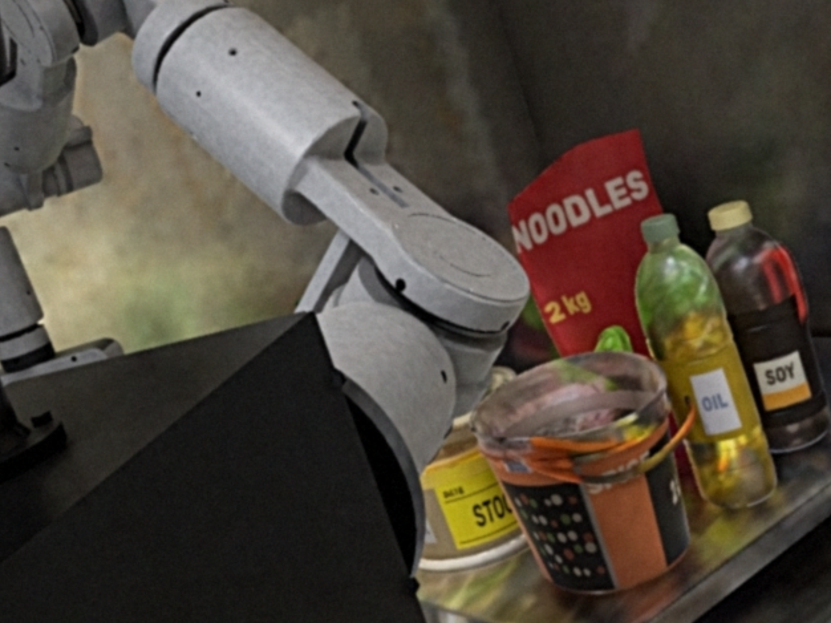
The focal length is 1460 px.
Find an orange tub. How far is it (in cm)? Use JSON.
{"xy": [590, 478], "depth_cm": 120.4}
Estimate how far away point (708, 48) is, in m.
1.73
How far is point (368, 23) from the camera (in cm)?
182.8
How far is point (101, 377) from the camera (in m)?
0.65
